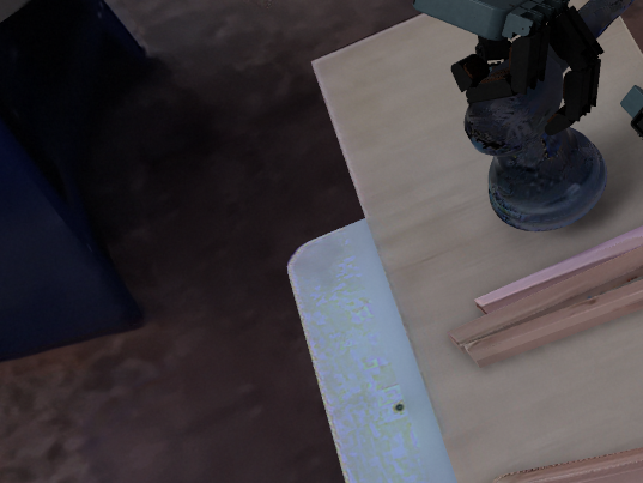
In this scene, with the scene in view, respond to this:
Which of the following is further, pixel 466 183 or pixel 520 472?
pixel 466 183

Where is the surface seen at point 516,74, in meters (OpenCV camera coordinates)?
(0.170, -0.145, 1.362)

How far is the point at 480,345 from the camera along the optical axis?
1.469m

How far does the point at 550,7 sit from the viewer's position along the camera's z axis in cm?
137.9

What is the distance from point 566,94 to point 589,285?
7.44 inches

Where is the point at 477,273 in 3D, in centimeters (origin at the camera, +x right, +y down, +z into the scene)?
(15.3, 3.2, 153.8)

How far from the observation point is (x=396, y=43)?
1772mm

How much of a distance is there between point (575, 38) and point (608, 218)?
0.708 ft

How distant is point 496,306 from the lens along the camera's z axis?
1490mm

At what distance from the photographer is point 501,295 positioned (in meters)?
1.496

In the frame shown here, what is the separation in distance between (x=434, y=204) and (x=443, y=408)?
0.807 ft

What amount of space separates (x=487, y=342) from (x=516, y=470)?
134 millimetres

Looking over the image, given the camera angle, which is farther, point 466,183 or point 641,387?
point 466,183

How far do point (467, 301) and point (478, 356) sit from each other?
77 millimetres

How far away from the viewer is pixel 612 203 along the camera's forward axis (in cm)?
153.6

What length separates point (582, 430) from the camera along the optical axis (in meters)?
1.395

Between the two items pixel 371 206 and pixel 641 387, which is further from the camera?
pixel 371 206

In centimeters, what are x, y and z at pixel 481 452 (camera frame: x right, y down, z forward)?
(14.5, 19.0, 141.5)

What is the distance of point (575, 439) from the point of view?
1392 millimetres

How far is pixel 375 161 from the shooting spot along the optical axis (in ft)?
5.490

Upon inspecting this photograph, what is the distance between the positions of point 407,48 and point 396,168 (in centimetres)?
17.5
